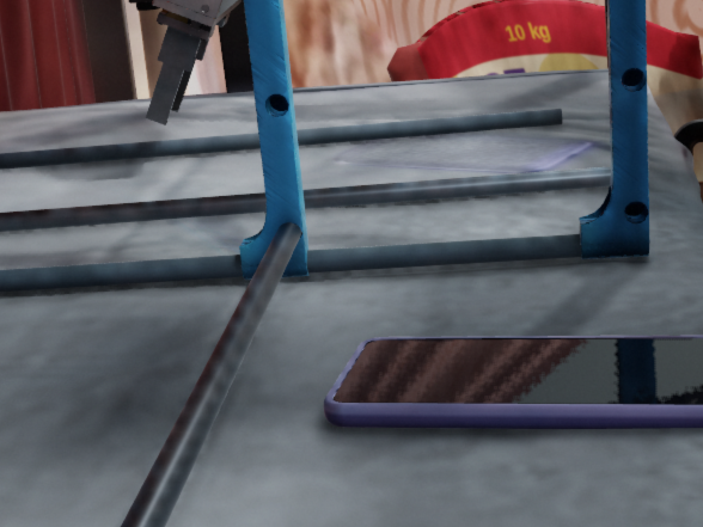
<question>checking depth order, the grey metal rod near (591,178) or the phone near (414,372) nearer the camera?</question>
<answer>phone</answer>
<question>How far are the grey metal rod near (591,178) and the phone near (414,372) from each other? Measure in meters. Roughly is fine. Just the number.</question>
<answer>0.34</answer>
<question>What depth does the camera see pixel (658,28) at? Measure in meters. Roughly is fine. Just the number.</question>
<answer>2.02</answer>
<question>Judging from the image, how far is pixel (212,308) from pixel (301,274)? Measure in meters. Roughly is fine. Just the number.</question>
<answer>0.06</answer>
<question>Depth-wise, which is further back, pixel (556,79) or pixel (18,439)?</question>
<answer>pixel (556,79)</answer>
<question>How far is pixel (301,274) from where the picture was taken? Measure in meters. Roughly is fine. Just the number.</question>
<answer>0.77</answer>
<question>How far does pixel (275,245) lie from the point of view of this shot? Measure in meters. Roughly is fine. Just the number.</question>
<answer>0.72</answer>
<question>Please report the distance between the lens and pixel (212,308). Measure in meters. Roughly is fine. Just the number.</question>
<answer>0.74</answer>
